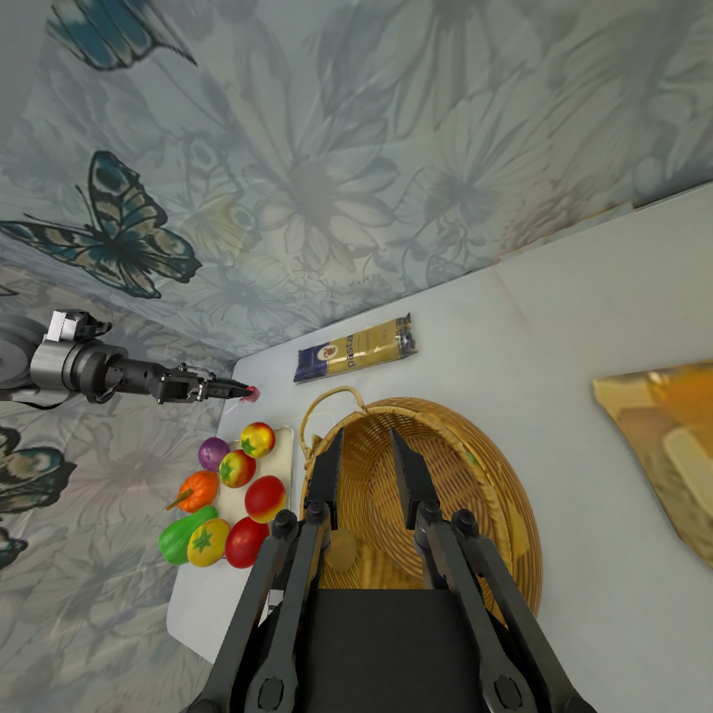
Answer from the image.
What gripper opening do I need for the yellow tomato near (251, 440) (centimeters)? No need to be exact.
7
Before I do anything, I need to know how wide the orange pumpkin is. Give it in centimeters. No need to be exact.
8
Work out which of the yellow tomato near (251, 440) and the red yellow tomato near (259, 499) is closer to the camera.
red yellow tomato
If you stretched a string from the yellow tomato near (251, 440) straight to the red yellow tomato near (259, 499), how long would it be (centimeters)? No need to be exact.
11
